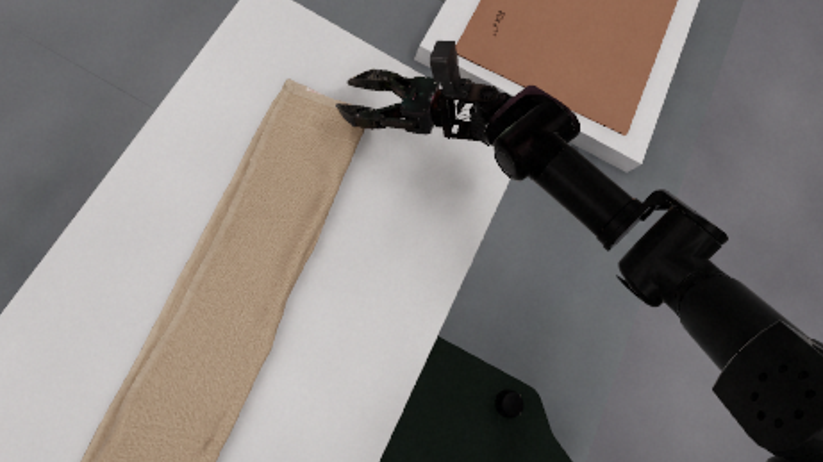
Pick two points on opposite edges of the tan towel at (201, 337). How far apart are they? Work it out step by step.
Actual size ≈ 17.5 cm
Edge pixels: (158, 315), (260, 368)
Apparent size = sqrt((260 - 158)^2 + (368 - 315)^2) = 115 px
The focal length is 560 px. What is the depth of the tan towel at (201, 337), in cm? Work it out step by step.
Distance = focal length * actual size / apparent size = 560 * 17.5 / 115 = 85.2 cm
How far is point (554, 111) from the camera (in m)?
0.833
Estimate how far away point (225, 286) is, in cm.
87.9
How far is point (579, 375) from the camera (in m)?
1.788
